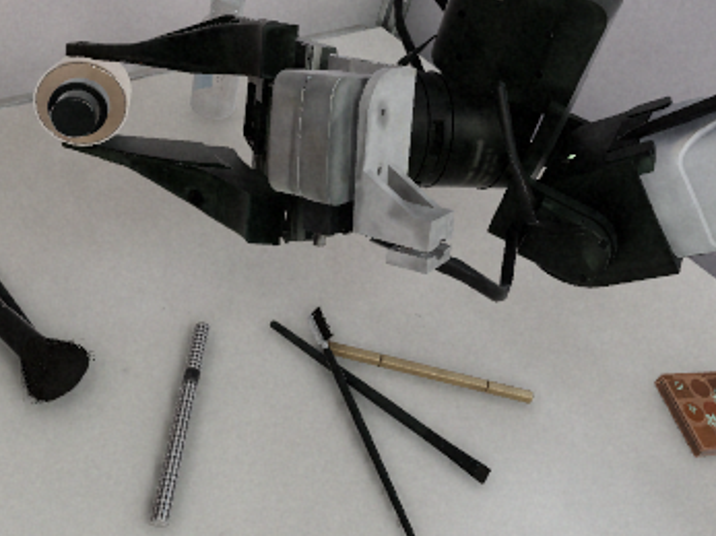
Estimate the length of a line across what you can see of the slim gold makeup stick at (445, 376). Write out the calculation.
True size ≈ 14.9 cm
Endpoints: (330, 347), (532, 398)
Size in pixels = √((532 - 330)² + (398 - 347)²) = 208 px
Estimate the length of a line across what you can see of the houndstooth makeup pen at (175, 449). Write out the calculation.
True size ≈ 8.5 cm
Endpoints: (158, 527), (191, 380)
Size in pixels = √((191 - 158)² + (527 - 380)²) = 151 px
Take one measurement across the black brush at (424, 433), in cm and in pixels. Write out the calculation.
True size ≈ 11.0 cm
Endpoints: (344, 378), (486, 476)
Size in pixels = √((486 - 344)² + (476 - 378)²) = 173 px
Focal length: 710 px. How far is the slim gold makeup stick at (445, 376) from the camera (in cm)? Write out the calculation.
Distance = focal length × true size / size in pixels = 710 × 14.9 / 208 = 50.9 cm
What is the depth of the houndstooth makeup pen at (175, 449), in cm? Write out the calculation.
Distance = focal length × true size / size in pixels = 710 × 8.5 / 151 = 40.0 cm
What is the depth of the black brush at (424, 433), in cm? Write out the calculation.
Distance = focal length × true size / size in pixels = 710 × 11.0 / 173 = 45.1 cm
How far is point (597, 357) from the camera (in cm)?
56.6
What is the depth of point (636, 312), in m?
0.622
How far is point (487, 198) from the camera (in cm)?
68.3
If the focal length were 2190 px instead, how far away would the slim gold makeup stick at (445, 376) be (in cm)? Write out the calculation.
Distance = focal length × true size / size in pixels = 2190 × 14.9 / 208 = 156.9 cm
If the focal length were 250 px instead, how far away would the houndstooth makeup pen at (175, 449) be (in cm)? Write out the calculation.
Distance = focal length × true size / size in pixels = 250 × 8.5 / 151 = 14.1 cm
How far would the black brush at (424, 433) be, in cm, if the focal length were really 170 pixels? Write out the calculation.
Distance = focal length × true size / size in pixels = 170 × 11.0 / 173 = 10.8 cm
